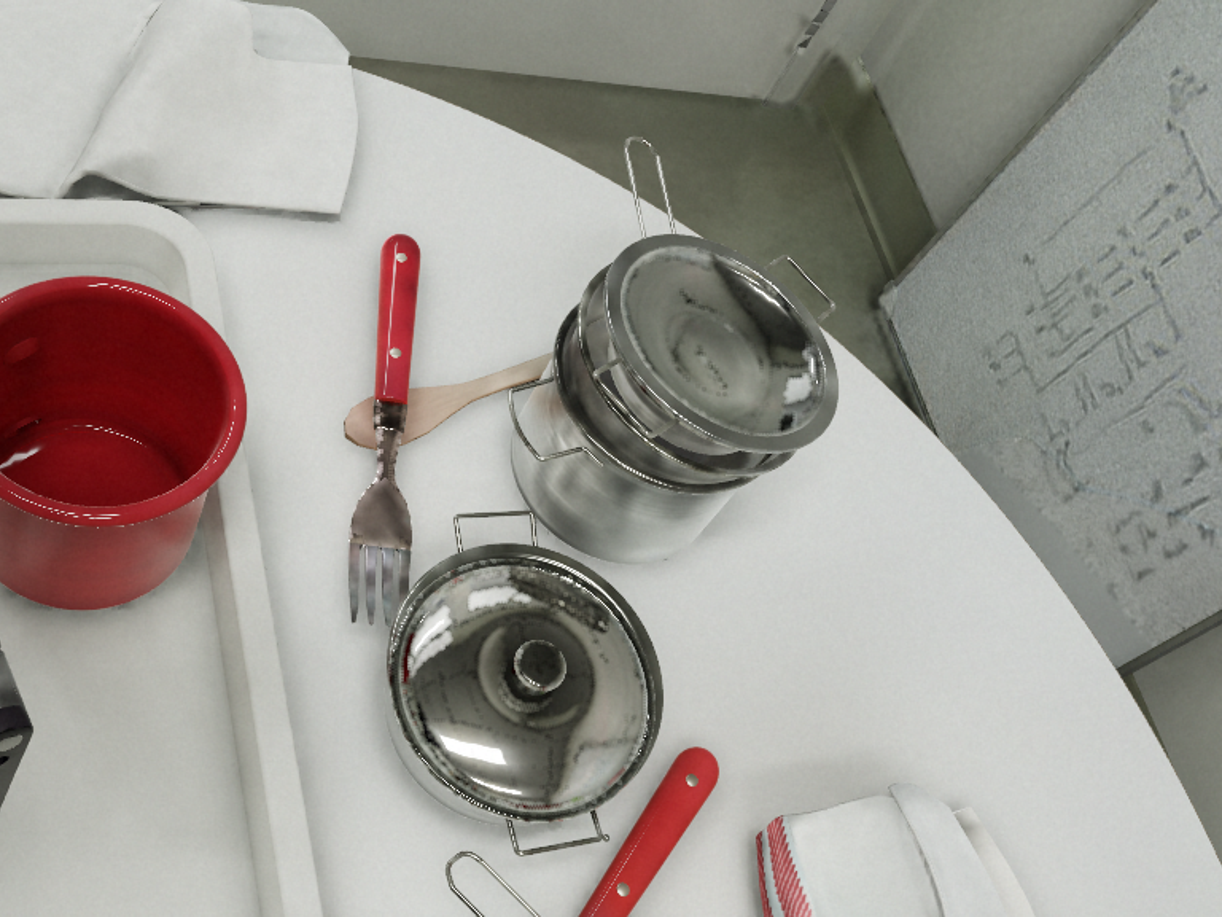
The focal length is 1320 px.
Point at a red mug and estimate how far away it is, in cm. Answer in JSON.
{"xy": [93, 390], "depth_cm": 47.3}
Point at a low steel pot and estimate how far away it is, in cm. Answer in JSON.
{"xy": [605, 586], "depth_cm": 48.1}
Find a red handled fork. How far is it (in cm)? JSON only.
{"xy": [393, 354], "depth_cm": 53.8}
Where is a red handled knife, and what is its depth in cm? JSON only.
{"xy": [688, 774], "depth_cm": 48.2}
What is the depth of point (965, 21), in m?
1.67
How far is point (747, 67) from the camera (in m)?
1.85
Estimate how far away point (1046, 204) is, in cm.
150.1
